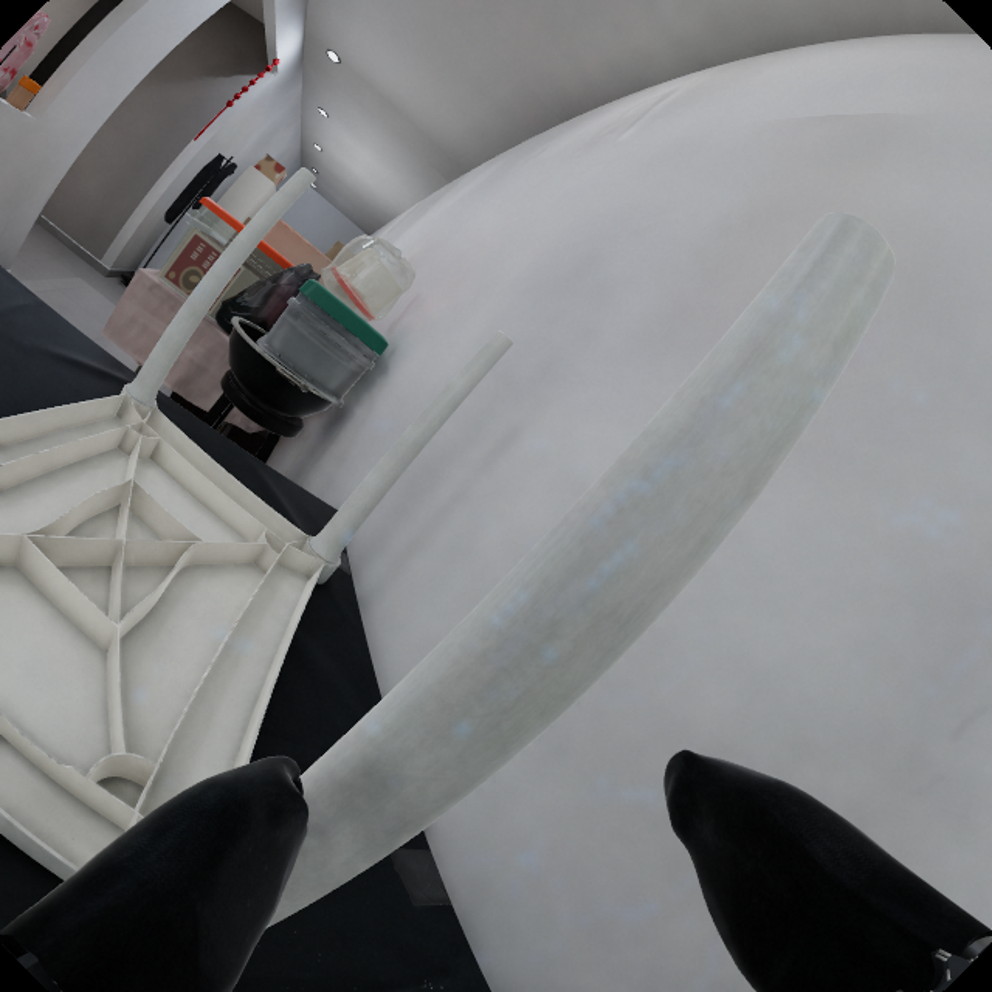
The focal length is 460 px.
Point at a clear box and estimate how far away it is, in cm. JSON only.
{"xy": [327, 358], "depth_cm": 111.9}
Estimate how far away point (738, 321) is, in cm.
9.3
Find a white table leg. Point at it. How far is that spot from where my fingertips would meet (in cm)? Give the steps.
Where the fingertips would meet: pixel (491, 818), depth ≈ 7.7 cm
White table leg: pixel (513, 667), depth ≈ 8.7 cm
Forward = object depth − fingertip depth = 8.7 − 7.7 = 1.0 cm
Right of the fingertips ≈ 0.4 cm
Down from the fingertips ≈ -3.1 cm
Straight-line distance = √(forward² + right² + down²) = √(1.0² + 0.4² + (-3.1)²) = 3.3 cm
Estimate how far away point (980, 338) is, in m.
0.22
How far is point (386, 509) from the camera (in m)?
0.77
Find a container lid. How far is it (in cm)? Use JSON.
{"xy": [347, 313], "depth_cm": 108.7}
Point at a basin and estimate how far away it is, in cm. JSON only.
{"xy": [244, 354], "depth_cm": 103.9}
